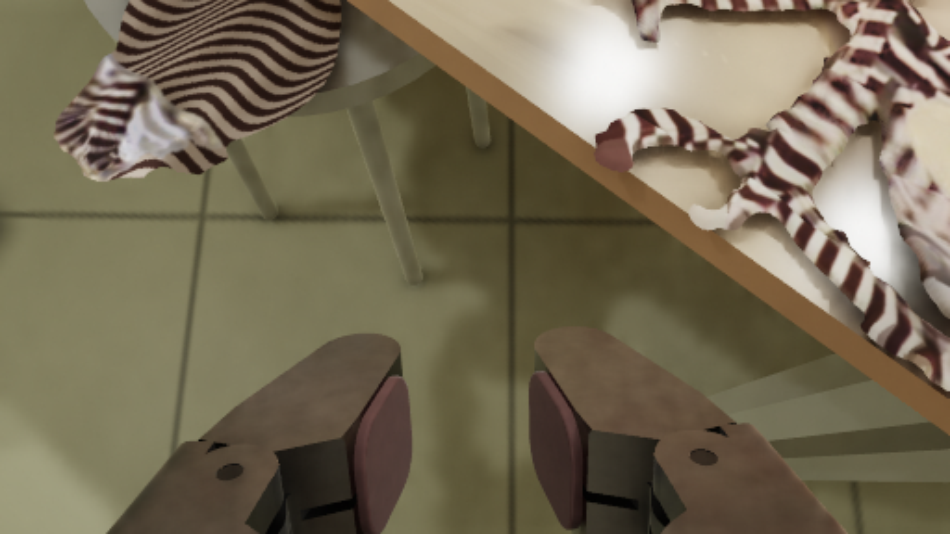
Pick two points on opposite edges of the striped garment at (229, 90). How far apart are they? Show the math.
Physical size ≈ 15.5 cm
Opposite edges: (81, 90), (318, 90)
Size in the image = 318 − 81 = 237 px
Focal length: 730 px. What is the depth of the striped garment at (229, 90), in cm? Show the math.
Distance from the camera = focal length × physical size / size in the image = 730 × 15.5 / 237 = 47.7 cm
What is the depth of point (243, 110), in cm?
47.9
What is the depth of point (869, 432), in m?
0.71
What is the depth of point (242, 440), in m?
0.15
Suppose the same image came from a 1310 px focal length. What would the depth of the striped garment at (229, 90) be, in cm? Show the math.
Distance from the camera = focal length × physical size / size in the image = 1310 × 15.5 / 237 = 85.7 cm
